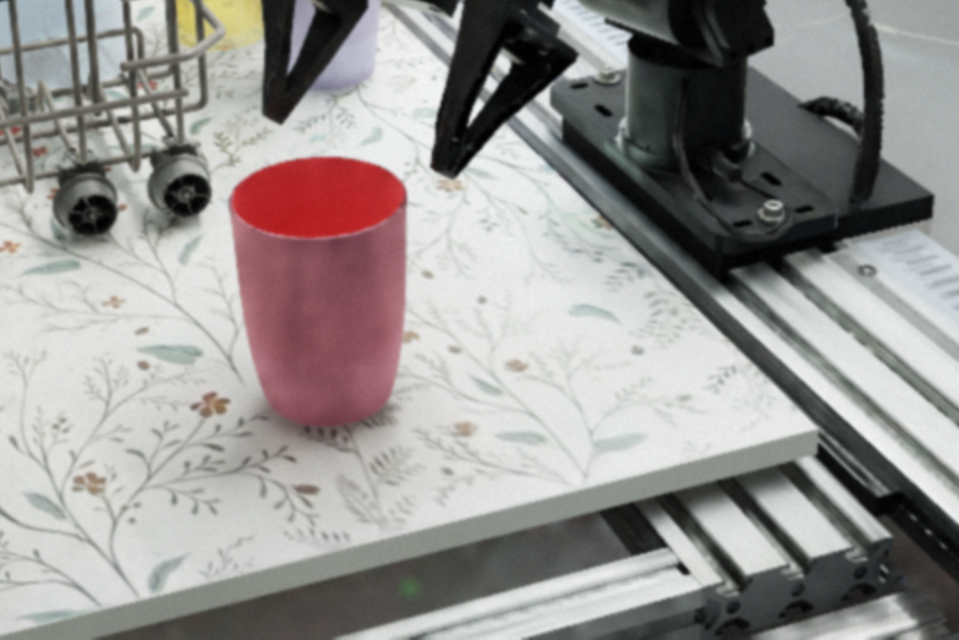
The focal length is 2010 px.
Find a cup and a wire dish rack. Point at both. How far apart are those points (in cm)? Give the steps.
Cup: at (339, 349), depth ≈ 87.2 cm
Wire dish rack: at (175, 189), depth ≈ 107.6 cm
Gap across the image ≈ 10.3 cm
Depth gap = 107.6 - 87.2 = 20.4 cm
Distance = √(gap across the image² + depth gap²) = √(10.3² + 20.4²) = 22.9 cm
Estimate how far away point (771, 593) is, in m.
0.836
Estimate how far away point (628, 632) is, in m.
0.823
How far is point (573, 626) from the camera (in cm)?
80.7
